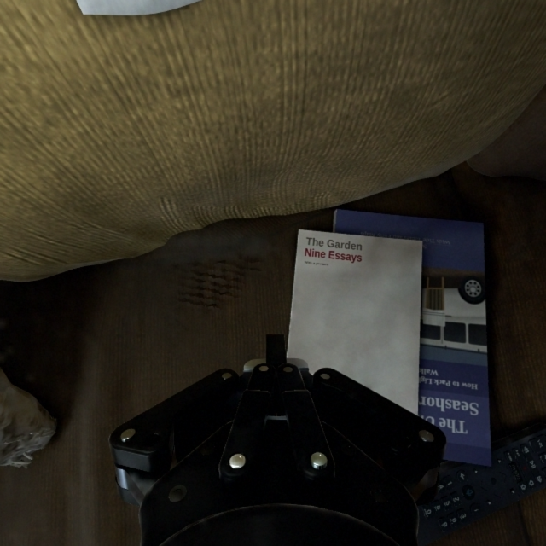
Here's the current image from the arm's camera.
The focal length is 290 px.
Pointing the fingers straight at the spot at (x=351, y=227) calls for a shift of 0.080 metres to the right and 0.064 metres up.
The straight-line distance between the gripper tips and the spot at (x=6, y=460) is 0.270 metres.
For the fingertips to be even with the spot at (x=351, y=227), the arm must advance 0.134 metres.
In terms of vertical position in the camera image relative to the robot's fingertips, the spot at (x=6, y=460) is further down.
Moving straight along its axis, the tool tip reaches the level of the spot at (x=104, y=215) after 0.033 metres.
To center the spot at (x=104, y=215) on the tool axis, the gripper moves 0.119 metres to the left and 0.084 metres up.
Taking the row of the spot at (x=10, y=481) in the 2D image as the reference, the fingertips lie above it.
